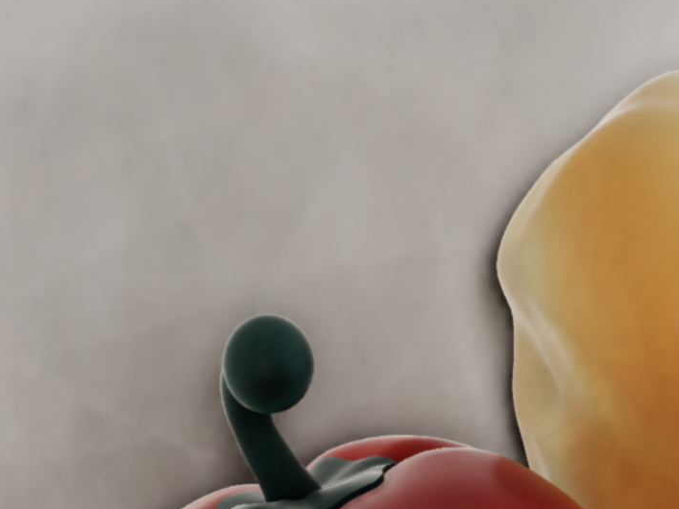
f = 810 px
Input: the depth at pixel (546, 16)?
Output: Pixel (546, 16) sits 140 millimetres from the camera.
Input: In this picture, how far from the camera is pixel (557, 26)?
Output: The camera sees pixel (557, 26) at a depth of 141 millimetres.
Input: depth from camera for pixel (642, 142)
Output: The distance between the lens and pixel (642, 142) is 108 millimetres.
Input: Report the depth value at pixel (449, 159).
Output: The distance from the camera to pixel (449, 159) is 138 millimetres.
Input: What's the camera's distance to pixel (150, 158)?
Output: Pixel (150, 158) sits 134 millimetres from the camera.
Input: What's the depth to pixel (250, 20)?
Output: Pixel (250, 20) appears at a camera distance of 137 millimetres.
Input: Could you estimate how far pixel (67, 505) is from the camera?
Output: Measured from the camera, pixel (67, 505) is 129 millimetres away.
